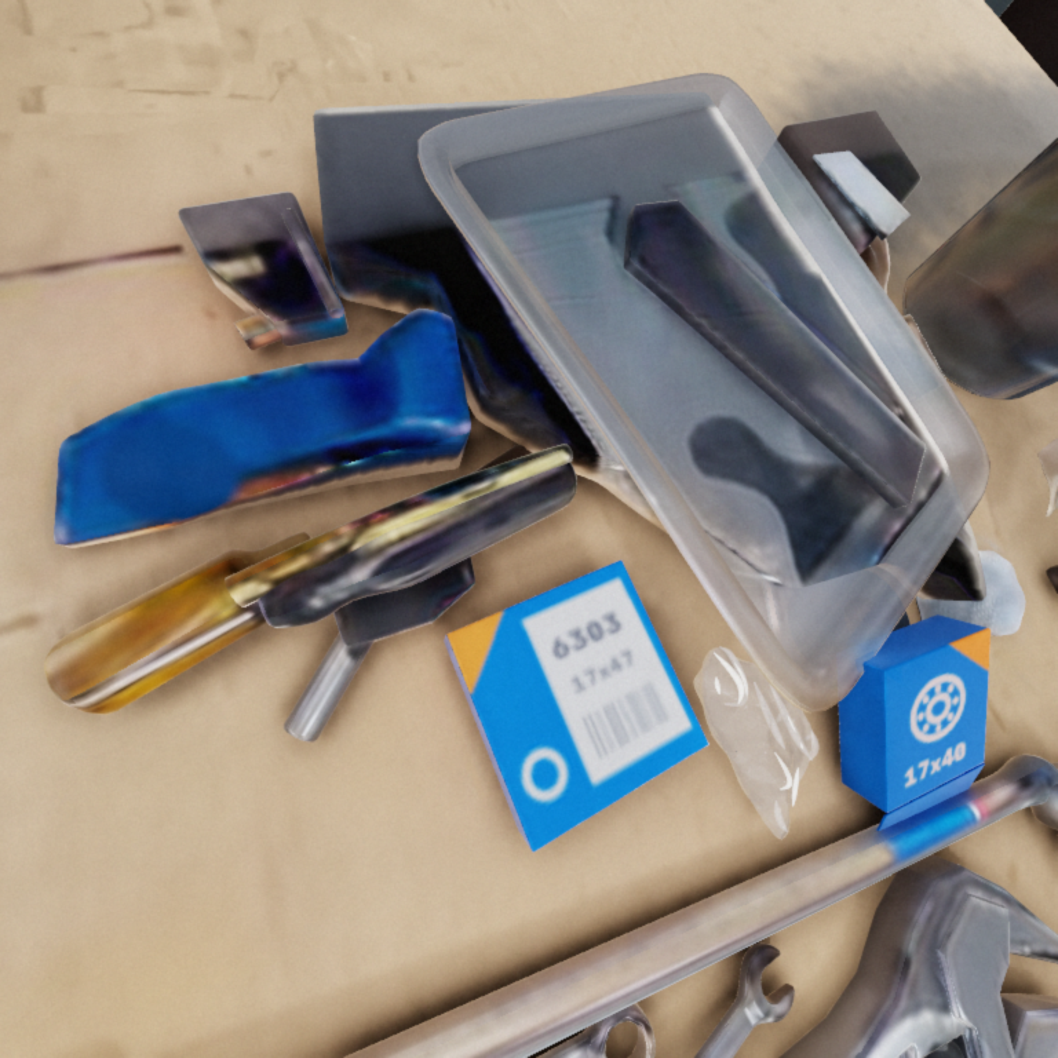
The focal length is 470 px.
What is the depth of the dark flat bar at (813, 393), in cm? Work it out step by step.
Physical size ≈ 12.2 cm
Opposite edges: (629, 212), (914, 492)
Size in pixels = √((914 − 629)² + (492 − 212)²) = 400 px
Depth = focal length × physical size / size in pixels = 470 × 12.2 / 400 = 14.3 cm
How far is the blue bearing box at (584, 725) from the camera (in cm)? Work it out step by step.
Physical size ≈ 4.9 cm
Opposite edges: (525, 600), (619, 798)
Size in pixels = √((619 − 525)² + (798 − 600)²) = 219 px
Depth = focal length × physical size / size in pixels = 470 × 4.9 / 219 = 10.5 cm
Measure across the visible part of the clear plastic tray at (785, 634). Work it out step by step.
Physical size ≈ 18.6 cm
Opposite edges: (562, 99), (908, 607)
Size in pixels = √((908 − 562)² + (607 − 99)²) = 615 px
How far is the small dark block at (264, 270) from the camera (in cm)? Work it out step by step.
Physical size ≈ 4.6 cm
Opposite edges: (234, 199), (296, 345)
Size in pixels = √((296 − 234)² + (345 − 199)²) = 159 px
Depth = focal length × physical size / size in pixels = 470 × 4.6 / 159 = 13.6 cm
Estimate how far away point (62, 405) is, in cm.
12.2
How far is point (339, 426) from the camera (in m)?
0.114
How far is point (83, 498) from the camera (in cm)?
10.8
